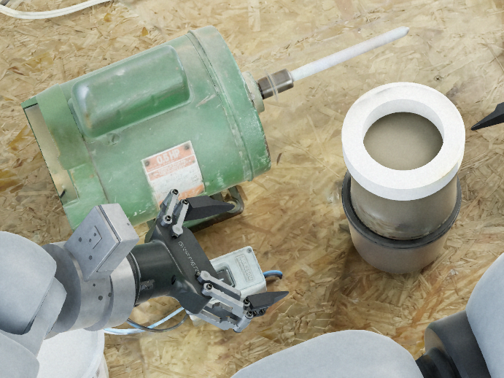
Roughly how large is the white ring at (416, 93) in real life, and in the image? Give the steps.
Real size ≈ 11.3 cm
Edges: (342, 141), (464, 141)
Size in the image = 464 - 342 = 122 px
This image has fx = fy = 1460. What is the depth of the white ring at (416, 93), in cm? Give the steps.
Depth = focal length * real size / size in the image = 1460 * 11.3 / 122 = 135.2 cm
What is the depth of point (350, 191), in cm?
147.4
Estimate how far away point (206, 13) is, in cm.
169.4
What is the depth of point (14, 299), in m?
1.15
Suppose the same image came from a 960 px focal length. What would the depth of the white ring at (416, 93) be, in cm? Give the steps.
Depth = focal length * real size / size in the image = 960 * 11.3 / 122 = 88.9 cm
